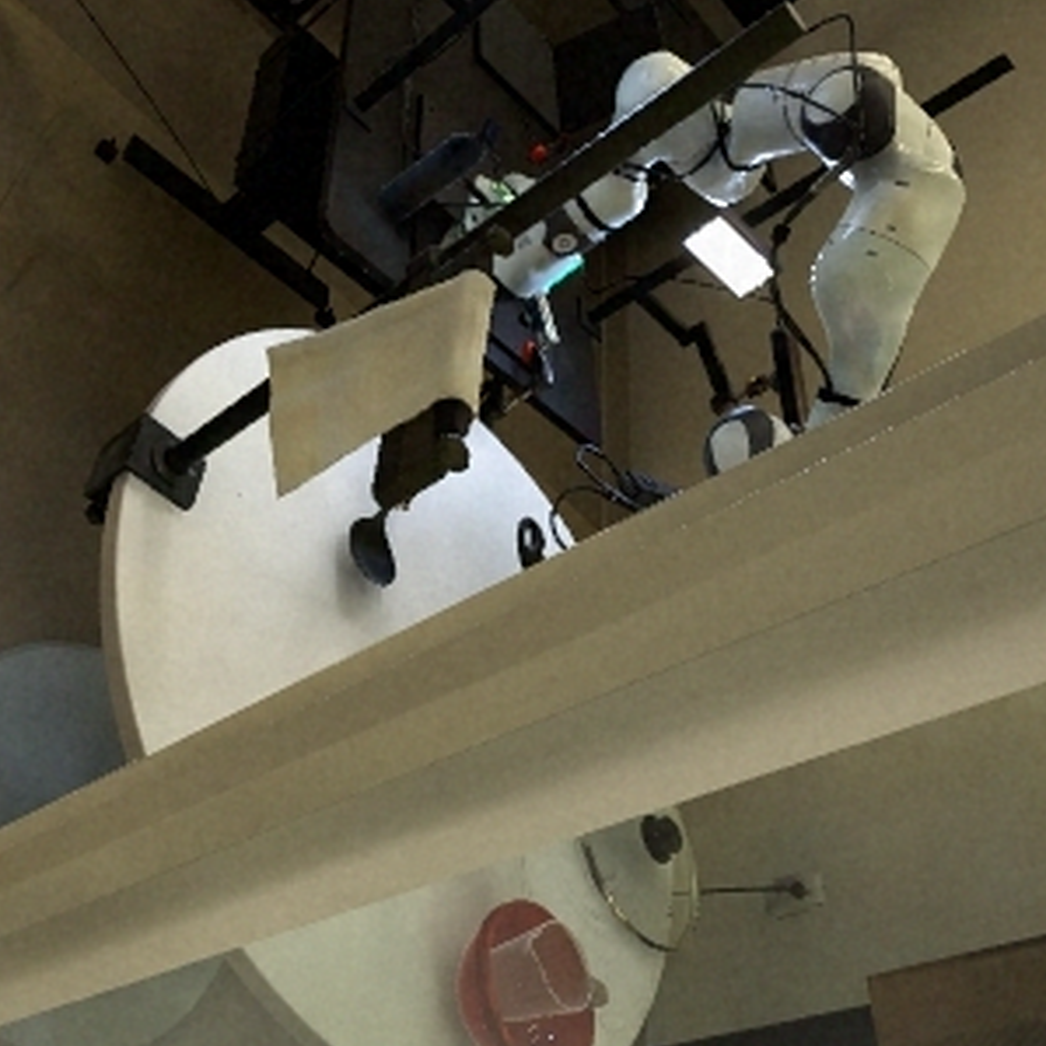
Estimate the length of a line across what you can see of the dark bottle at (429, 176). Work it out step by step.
Actual span ≈ 20.2 cm
Opposite edges: (384, 210), (497, 126)
Span in pixels = sqrt((497 - 384)^2 + (210 - 126)^2) = 141 px
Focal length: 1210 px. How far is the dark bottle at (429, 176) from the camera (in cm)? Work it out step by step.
Depth = focal length * actual span / span in pixels = 1210 * 20.2 / 141 = 173.3 cm
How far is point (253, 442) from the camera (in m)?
1.352
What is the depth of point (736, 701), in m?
0.384
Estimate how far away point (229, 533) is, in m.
1.253
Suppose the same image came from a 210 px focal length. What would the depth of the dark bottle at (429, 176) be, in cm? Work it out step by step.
Depth = focal length * actual span / span in pixels = 210 * 20.2 / 141 = 30.1 cm
